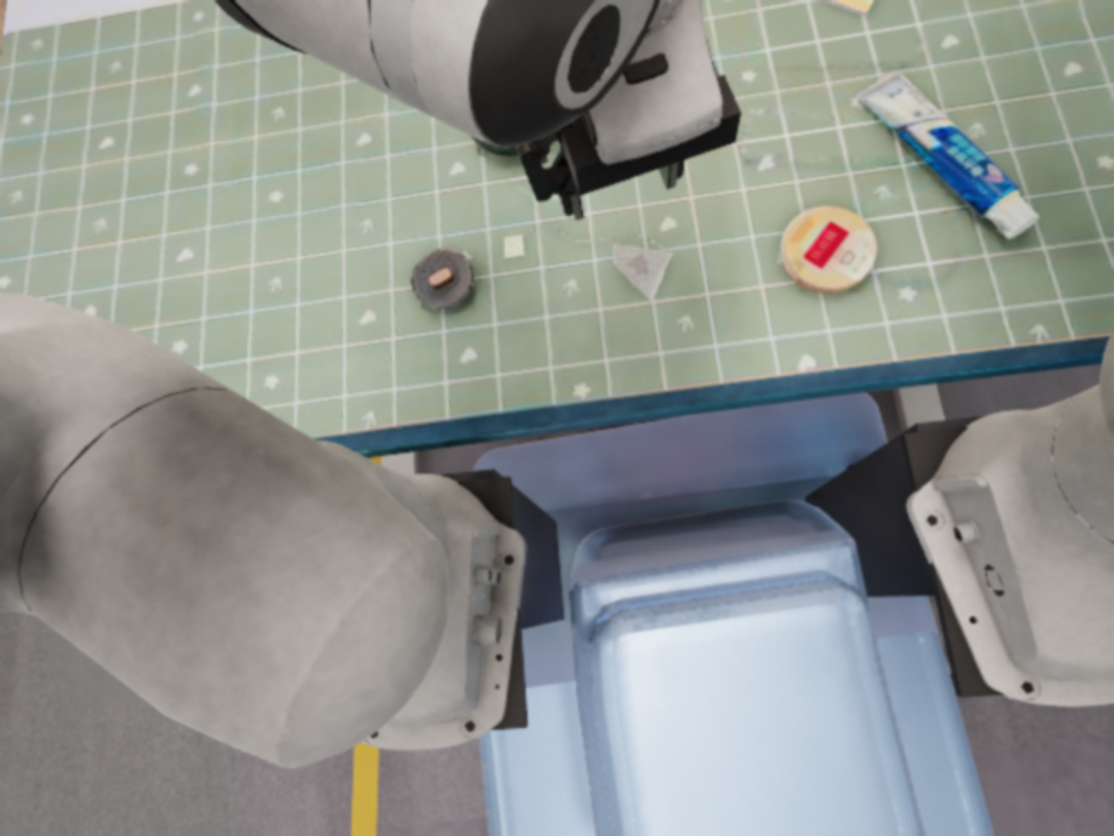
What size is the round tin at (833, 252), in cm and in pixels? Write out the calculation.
True span ≈ 8.0 cm
Endpoints: (786, 229), (870, 270)
Apparent span = sqrt((870 - 786)^2 + (270 - 229)^2) = 93 px
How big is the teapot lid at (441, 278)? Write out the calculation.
True span ≈ 6.0 cm
Endpoints: (410, 278), (473, 278)
Apparent span = 473 - 410 = 63 px
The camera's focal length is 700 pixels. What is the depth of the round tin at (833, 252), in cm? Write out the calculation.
Depth = focal length * true span / apparent span = 700 * 8.0 / 93 = 60.2 cm
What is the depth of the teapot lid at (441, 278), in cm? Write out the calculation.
Depth = focal length * true span / apparent span = 700 * 6.0 / 63 = 66.7 cm
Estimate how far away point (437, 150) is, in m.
0.710
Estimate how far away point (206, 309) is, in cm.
69.8
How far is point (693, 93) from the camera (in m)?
0.339
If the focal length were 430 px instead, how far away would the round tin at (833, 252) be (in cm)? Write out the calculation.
Depth = focal length * true span / apparent span = 430 * 8.0 / 93 = 37.0 cm
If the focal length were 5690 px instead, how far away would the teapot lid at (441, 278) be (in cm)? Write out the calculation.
Depth = focal length * true span / apparent span = 5690 * 6.0 / 63 = 541.9 cm
